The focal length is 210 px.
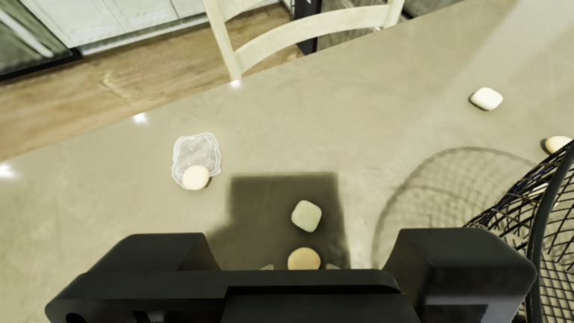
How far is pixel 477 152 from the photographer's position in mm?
204

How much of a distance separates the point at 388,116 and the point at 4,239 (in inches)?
14.91

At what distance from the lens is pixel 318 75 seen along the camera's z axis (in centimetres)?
26.0

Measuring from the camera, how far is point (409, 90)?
0.24 m

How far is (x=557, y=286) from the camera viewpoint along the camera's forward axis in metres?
0.15

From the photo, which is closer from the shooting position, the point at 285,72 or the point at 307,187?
the point at 307,187

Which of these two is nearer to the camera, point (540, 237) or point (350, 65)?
point (540, 237)

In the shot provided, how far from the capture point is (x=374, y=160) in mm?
203

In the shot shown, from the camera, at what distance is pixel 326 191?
190 millimetres

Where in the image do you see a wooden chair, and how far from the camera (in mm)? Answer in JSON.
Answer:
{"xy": [304, 32], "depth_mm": 485}

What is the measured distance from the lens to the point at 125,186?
198 mm

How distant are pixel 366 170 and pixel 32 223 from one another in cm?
30.8

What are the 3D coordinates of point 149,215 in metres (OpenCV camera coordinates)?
(-0.124, 0.049, 0.184)

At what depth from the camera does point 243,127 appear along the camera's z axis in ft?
0.74

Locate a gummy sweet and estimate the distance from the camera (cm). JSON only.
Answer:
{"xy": [197, 178], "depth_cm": 18.5}

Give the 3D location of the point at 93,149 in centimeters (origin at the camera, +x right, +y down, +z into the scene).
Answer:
(-20.5, -1.3, 21.9)

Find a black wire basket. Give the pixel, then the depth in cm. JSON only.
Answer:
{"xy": [534, 316], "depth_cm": 5.8}

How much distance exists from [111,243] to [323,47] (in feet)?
4.75

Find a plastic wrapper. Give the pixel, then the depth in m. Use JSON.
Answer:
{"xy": [195, 152], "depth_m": 0.204}

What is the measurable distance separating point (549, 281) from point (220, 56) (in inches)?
76.95

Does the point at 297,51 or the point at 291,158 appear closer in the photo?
the point at 291,158
